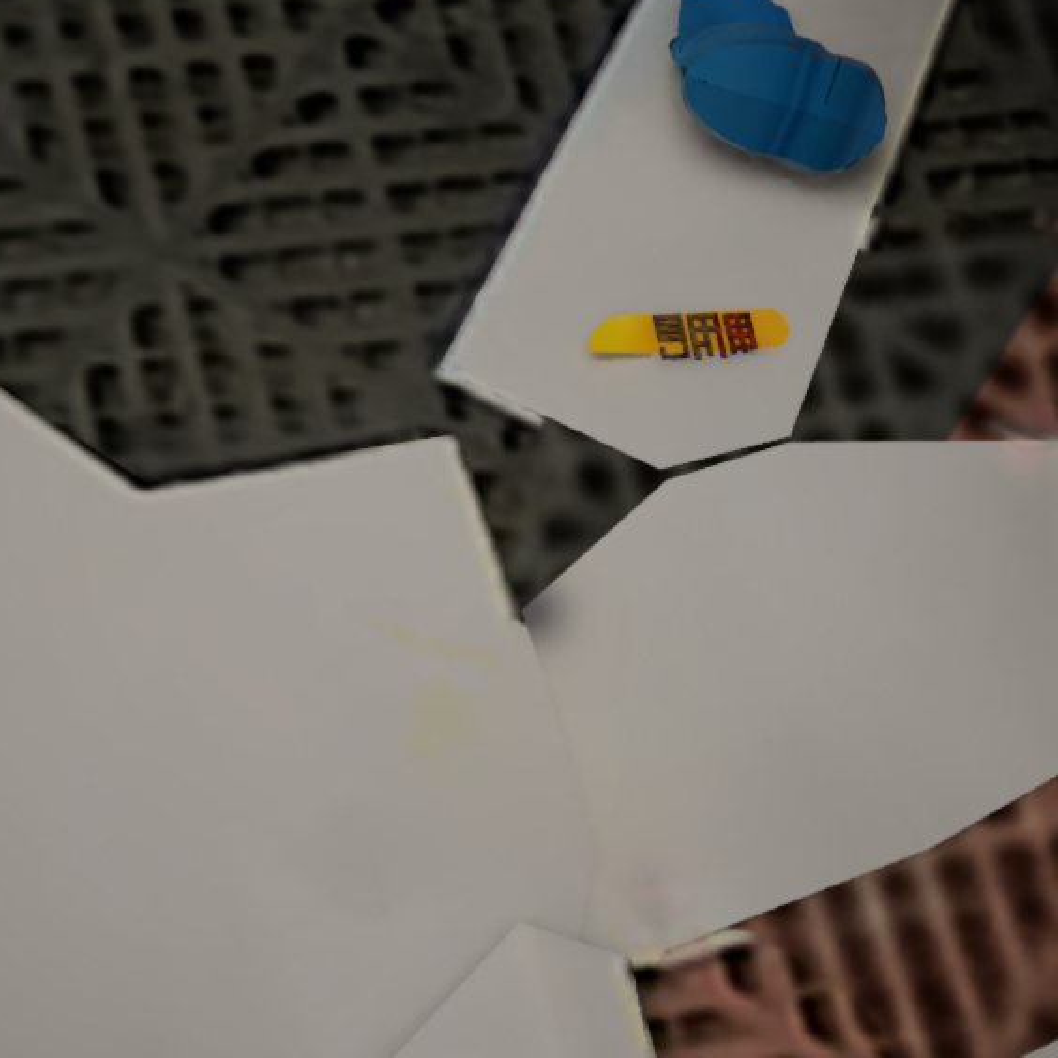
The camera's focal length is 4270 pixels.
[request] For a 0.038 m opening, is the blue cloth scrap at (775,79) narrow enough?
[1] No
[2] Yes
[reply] 1
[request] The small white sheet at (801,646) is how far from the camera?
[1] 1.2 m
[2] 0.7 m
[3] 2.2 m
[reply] 3
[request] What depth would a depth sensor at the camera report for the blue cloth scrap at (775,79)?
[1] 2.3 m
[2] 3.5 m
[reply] 1
